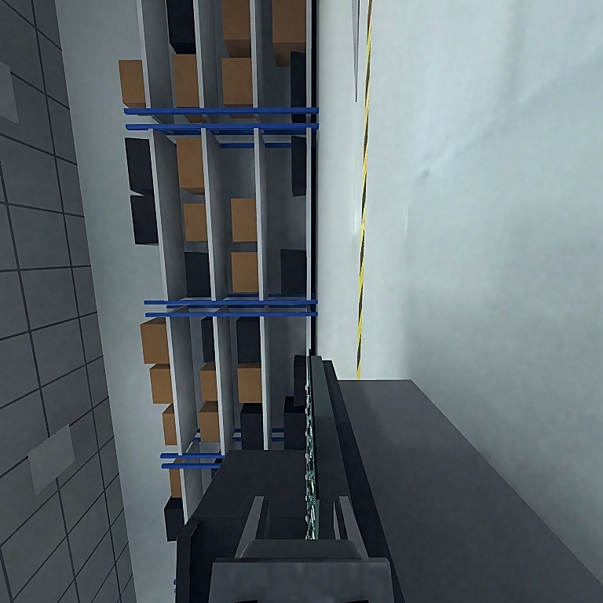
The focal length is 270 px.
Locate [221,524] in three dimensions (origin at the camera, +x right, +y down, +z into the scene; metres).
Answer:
(-0.196, 0.546, 0.671)

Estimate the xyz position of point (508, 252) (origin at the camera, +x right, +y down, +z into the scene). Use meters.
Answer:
(0.173, -0.041, 0.229)

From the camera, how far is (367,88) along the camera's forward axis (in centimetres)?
71.5

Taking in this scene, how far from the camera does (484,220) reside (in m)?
0.259

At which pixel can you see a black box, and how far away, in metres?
(184, 539), 0.610 metres

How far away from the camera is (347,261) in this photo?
3.409 ft

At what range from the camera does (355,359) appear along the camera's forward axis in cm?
89.4

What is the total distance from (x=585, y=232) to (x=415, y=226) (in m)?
0.259

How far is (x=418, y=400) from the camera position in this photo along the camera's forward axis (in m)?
0.369

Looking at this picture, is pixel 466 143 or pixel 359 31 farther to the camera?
pixel 359 31

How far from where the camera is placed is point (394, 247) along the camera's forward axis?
1.675 feet

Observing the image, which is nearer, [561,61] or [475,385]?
[561,61]

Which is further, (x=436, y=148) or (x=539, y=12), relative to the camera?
(x=436, y=148)

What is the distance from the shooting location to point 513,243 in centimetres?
22.3

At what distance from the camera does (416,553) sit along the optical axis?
17.6 cm

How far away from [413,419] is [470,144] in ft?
1.008

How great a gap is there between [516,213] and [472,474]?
22.6 centimetres

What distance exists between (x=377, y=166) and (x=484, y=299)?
1.564 ft

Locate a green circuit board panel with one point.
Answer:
[311,501]
